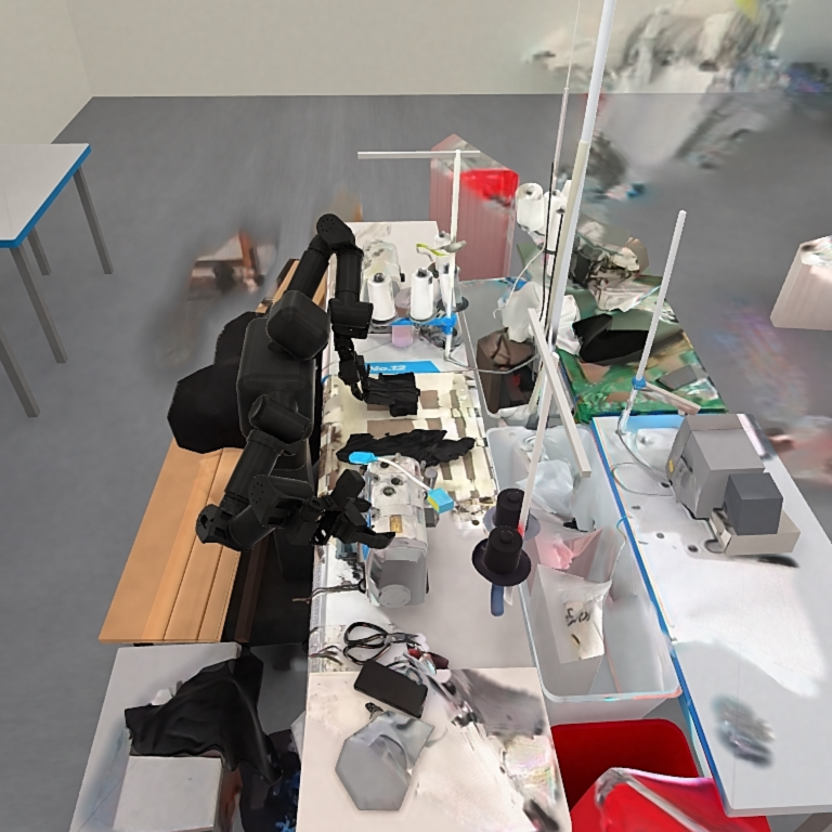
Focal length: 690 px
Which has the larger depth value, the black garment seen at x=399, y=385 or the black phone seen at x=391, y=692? The black garment
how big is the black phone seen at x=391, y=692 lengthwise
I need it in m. 0.16 metres
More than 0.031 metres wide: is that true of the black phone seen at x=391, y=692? Yes
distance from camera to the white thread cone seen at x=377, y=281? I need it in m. 2.28 metres
